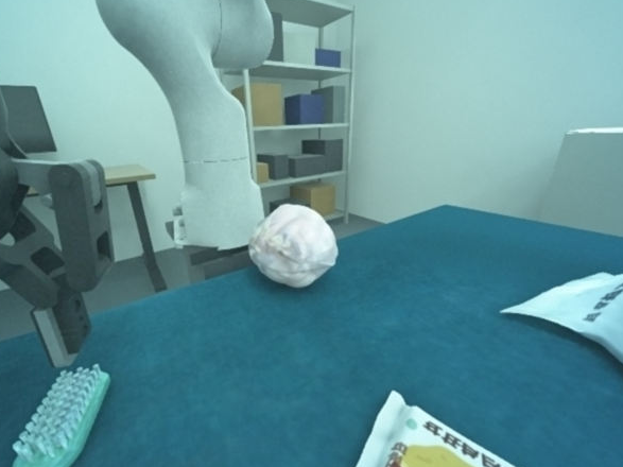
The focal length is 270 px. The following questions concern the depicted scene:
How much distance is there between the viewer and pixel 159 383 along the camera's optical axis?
0.208 metres

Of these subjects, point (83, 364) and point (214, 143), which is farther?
point (214, 143)

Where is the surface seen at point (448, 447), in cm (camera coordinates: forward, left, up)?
(15.8, -7.2, -11.8)

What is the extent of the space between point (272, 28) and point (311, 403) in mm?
509

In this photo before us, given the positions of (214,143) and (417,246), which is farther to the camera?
(417,246)

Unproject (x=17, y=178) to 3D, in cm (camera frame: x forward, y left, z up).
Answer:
(9.6, 12.3, 2.3)

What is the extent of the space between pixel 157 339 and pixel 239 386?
10.9 centimetres

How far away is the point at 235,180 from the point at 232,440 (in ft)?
1.103

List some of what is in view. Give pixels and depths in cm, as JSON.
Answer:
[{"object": "pinkish-white lumpy ball", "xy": [289, 258], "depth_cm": 29.9}]

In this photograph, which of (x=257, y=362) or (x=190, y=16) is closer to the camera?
(x=257, y=362)

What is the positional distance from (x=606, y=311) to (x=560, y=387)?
0.302 feet

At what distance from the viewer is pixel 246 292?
0.335m

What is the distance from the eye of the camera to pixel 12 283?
10.2cm

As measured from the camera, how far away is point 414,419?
17.1 centimetres

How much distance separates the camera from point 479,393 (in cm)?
21.9

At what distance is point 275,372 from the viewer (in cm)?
22.5

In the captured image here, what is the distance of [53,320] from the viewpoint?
0.380 ft

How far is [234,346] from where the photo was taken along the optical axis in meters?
0.249
